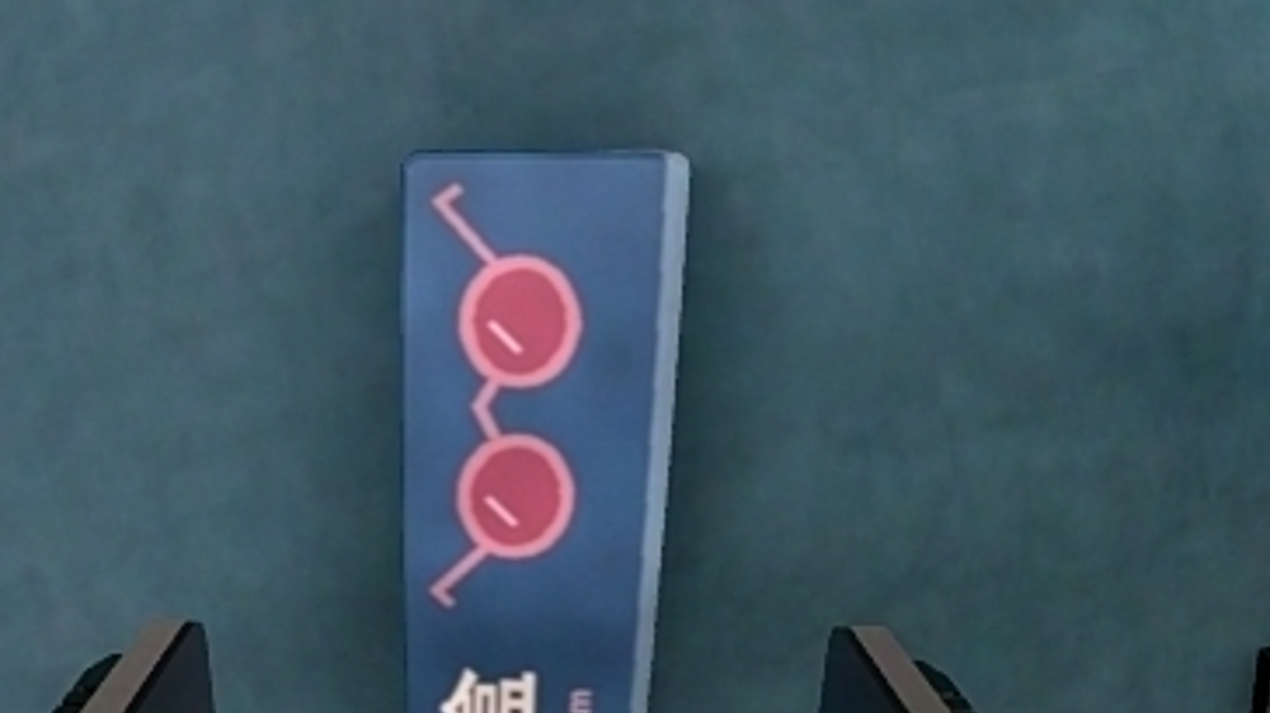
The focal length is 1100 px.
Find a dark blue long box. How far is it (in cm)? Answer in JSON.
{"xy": [530, 363], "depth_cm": 18.1}
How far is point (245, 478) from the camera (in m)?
0.224
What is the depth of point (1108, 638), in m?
0.236
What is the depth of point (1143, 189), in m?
0.207
